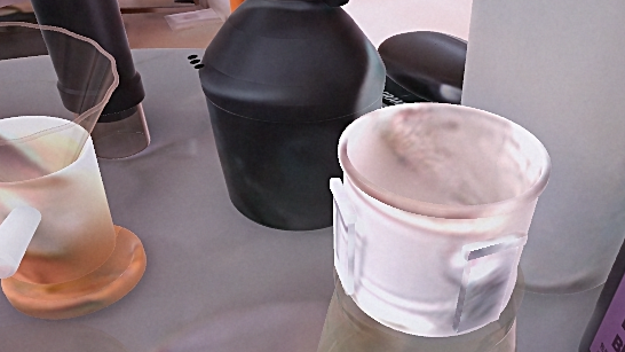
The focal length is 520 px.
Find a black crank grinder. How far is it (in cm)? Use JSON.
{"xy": [258, 96], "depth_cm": 28.4}
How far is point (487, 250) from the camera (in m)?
0.147
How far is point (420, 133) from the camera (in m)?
0.192
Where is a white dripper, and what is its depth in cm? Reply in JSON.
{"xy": [424, 167], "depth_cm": 20.1}
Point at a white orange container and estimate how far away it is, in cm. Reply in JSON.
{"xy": [73, 227], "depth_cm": 26.9}
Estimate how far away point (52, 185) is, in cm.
24.8
